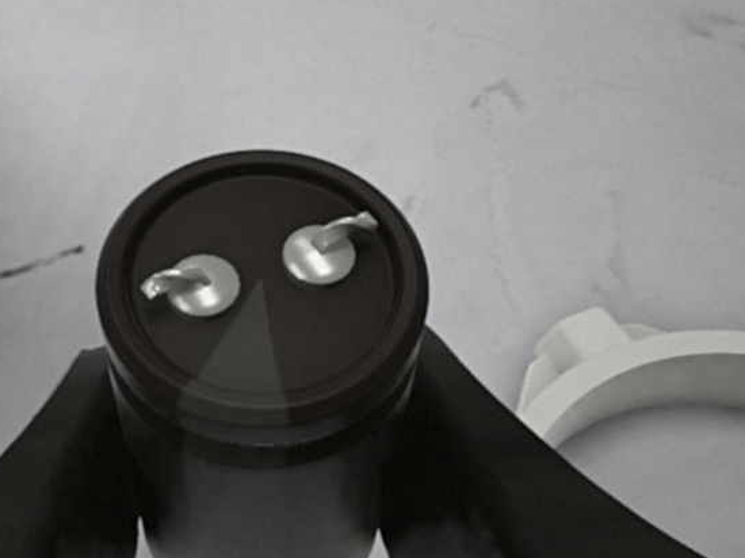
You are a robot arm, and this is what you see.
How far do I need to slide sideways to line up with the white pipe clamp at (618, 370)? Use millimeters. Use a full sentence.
With respect to the gripper tips, the lateral displacement of the white pipe clamp at (618, 370) is 76mm to the right.

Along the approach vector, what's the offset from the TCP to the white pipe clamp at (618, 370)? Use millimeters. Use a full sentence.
Looking down the gripper's axis, the fingertips are behind the white pipe clamp at (618, 370) by 69mm.

